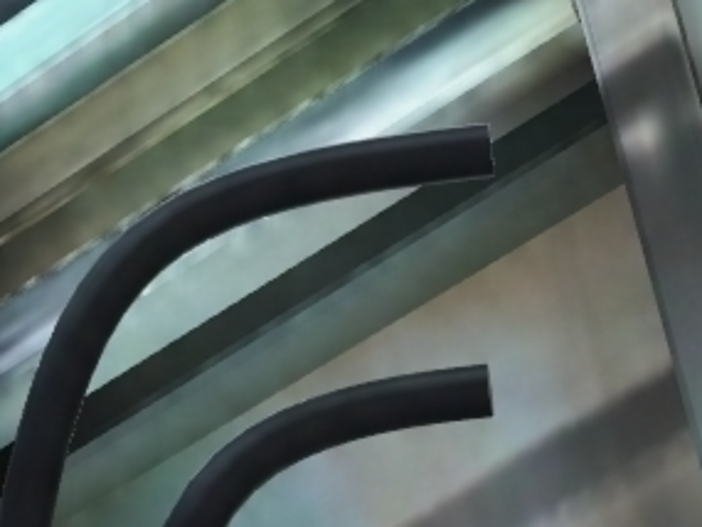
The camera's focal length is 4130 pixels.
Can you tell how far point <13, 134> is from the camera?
58.1 centimetres
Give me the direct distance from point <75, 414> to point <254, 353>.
8.6 centimetres
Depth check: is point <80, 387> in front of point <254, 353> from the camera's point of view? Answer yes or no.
Yes
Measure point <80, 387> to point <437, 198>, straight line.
8.7 centimetres
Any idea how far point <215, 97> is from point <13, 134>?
4.4 centimetres
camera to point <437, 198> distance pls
55.0 centimetres
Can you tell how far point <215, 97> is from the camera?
54.9 centimetres
